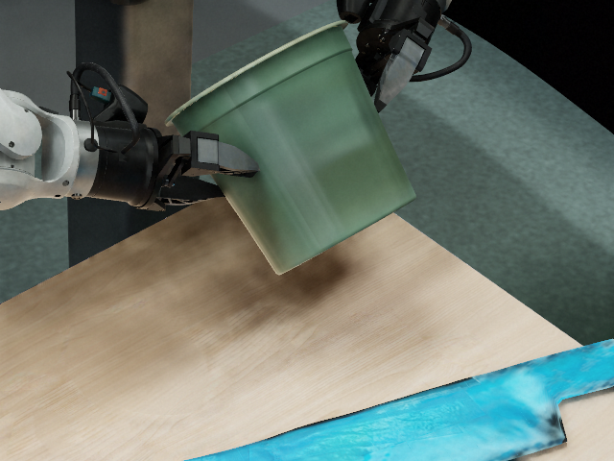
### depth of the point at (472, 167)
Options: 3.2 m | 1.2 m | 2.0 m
3.2 m

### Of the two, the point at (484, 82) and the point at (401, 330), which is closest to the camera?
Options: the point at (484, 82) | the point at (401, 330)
the point at (401, 330)

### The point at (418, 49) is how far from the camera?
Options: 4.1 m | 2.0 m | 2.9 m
2.0 m

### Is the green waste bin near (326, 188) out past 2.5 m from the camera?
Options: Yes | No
No

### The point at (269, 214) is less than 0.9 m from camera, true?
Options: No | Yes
No

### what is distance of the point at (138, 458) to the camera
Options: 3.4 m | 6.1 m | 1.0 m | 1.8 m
1.8 m

